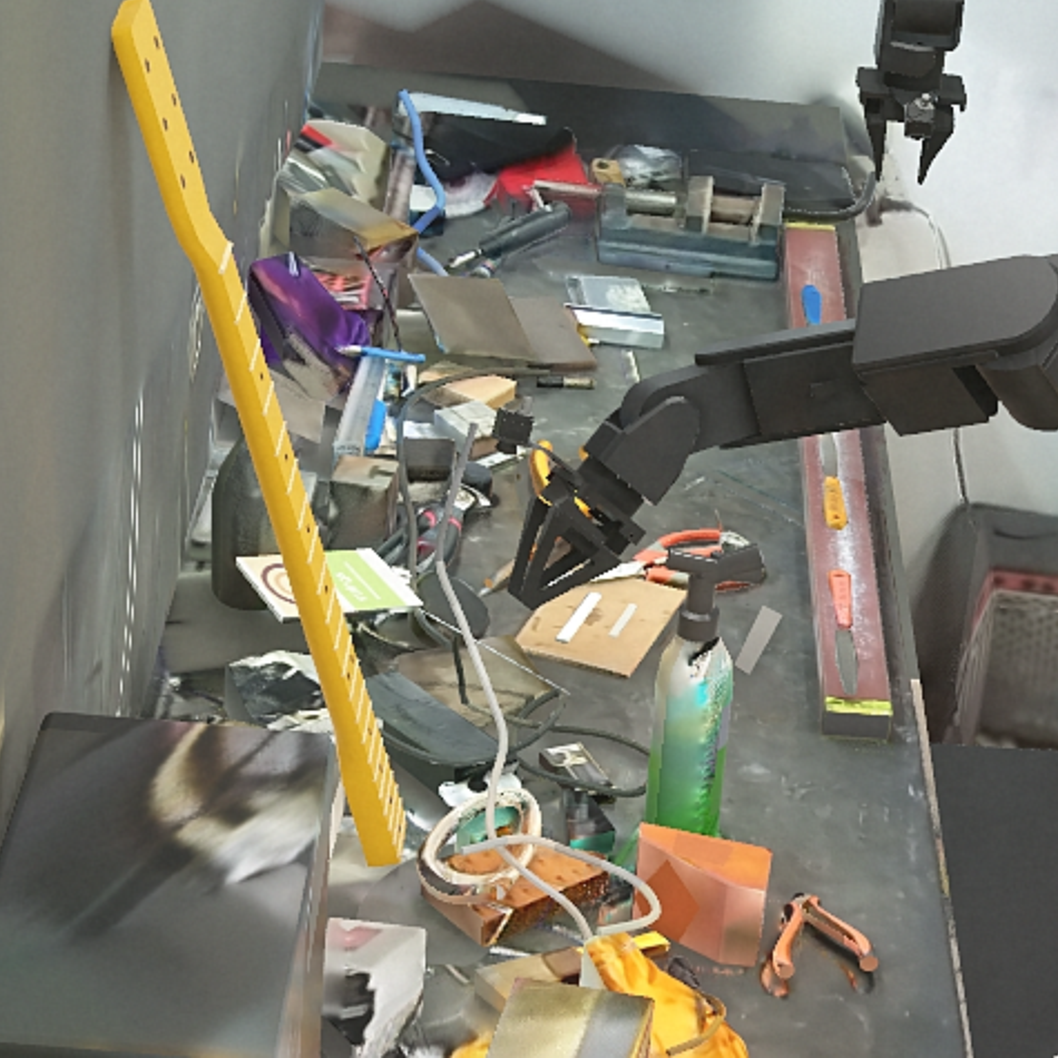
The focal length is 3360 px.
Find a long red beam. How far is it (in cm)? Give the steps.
Location: (849, 551)
Endpoints: (811, 588), (877, 583)
Apparent size = sqrt((877 - 811)^2 + (588 - 583)^2) = 66 px
Real size ≈ 5.7 cm
Distance = focal length * real size / apparent size = 3360 * 5.7 / 66 = 290.2 cm
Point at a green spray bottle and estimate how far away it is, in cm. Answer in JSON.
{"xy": [698, 720], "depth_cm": 237.6}
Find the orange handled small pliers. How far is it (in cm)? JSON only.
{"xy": [802, 907], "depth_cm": 236.7}
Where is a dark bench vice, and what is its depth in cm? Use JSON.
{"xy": [751, 250], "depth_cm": 332.3}
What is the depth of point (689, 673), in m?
2.362
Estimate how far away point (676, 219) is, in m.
3.352
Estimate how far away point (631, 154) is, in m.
3.526
